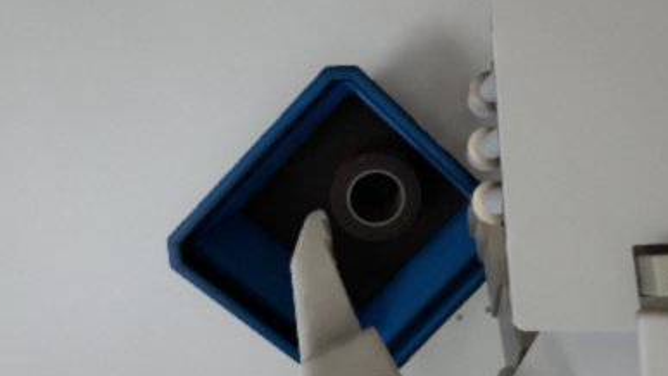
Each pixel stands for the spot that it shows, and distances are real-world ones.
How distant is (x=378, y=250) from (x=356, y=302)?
3.3 cm

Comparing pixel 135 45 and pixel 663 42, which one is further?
pixel 135 45

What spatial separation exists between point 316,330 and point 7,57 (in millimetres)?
217

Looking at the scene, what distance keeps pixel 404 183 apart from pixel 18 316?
8.74 inches

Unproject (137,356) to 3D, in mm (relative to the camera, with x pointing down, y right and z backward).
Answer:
(91, -104, -263)

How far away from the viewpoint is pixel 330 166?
218mm

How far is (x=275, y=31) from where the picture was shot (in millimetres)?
206

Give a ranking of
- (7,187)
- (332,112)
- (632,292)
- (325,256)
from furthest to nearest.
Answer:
(7,187) > (332,112) > (325,256) > (632,292)

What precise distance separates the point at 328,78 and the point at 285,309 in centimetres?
11.0

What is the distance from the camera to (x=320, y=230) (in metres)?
0.138

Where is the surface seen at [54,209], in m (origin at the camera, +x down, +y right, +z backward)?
(0.008, -0.140, -0.244)

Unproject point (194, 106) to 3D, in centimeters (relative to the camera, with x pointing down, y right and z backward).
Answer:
(-4.4, -6.9, -22.1)

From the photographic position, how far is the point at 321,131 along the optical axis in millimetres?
214

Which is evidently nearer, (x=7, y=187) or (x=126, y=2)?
(x=126, y=2)

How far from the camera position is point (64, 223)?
0.246m

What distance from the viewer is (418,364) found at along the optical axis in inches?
9.78

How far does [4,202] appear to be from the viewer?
246 millimetres

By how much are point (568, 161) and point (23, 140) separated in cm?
26.8

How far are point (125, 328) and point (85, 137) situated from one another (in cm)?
10.8

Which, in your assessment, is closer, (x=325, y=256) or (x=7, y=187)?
(x=325, y=256)

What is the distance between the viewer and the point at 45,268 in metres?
0.254

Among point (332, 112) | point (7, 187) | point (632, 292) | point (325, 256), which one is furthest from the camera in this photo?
point (7, 187)

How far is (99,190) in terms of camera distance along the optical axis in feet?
0.784
